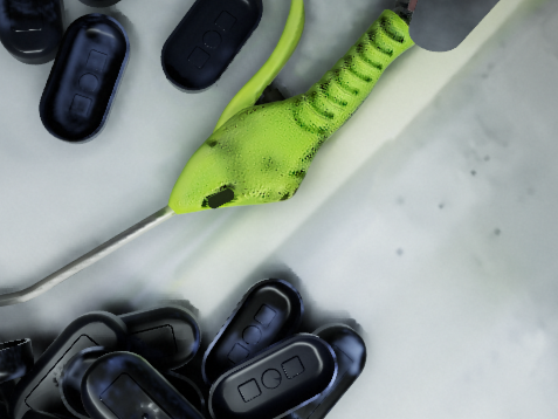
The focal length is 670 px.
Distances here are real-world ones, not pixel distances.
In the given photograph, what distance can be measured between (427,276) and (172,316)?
121 mm

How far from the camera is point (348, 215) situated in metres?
0.313

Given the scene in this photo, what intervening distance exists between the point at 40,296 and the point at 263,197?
0.107m

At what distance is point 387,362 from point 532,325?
0.245ft

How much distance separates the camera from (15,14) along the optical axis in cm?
28.6

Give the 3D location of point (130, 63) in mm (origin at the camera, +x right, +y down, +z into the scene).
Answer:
(-67, -66, 304)

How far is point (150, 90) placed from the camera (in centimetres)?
30.5

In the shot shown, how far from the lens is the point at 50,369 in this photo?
27.1 centimetres

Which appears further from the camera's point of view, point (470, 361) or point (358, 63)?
point (470, 361)

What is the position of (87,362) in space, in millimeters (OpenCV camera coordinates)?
(-77, 61, 271)

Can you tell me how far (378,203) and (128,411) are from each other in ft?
0.475

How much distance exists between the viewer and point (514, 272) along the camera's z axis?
32.2 centimetres

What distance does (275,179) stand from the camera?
0.286 metres

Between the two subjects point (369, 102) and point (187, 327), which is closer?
point (187, 327)

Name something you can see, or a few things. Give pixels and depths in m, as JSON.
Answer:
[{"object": "green air blow gun", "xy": [267, 146], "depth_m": 0.286}]

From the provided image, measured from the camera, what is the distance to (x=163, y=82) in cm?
30.6

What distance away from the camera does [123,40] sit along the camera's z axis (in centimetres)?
30.0
